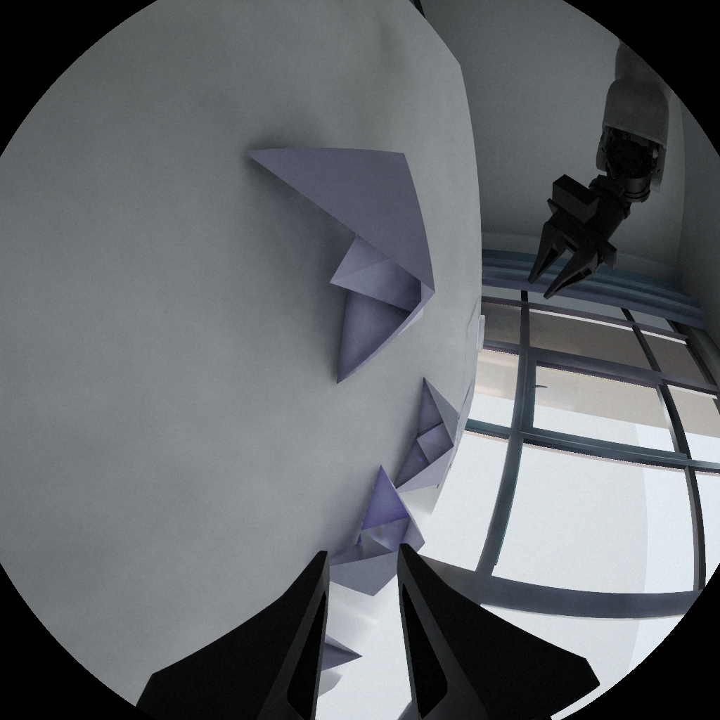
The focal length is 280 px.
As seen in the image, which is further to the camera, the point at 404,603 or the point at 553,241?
the point at 553,241

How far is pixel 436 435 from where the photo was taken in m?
0.368

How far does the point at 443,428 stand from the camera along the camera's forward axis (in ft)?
1.224

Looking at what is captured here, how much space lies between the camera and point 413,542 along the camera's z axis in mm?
234

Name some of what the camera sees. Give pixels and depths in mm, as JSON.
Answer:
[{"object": "paper boat", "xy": [426, 452], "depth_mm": 364}, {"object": "folded paper", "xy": [396, 275], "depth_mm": 153}]

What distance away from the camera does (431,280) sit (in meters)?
0.109

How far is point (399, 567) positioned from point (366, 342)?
137 millimetres

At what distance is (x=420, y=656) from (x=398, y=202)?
6.52 inches

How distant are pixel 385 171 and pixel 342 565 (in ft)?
0.908

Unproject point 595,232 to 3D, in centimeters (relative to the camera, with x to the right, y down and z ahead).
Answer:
(25.5, -13.8, 21.1)

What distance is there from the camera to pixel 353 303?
0.189m

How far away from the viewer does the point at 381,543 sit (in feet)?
0.790

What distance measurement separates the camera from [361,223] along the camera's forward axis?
106 millimetres

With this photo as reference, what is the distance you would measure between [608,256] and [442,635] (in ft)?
1.205

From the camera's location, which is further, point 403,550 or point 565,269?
point 565,269

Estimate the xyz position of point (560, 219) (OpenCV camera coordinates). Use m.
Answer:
(0.229, -0.161, 0.241)

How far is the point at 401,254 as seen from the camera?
0.355 ft

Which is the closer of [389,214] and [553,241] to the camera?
[389,214]
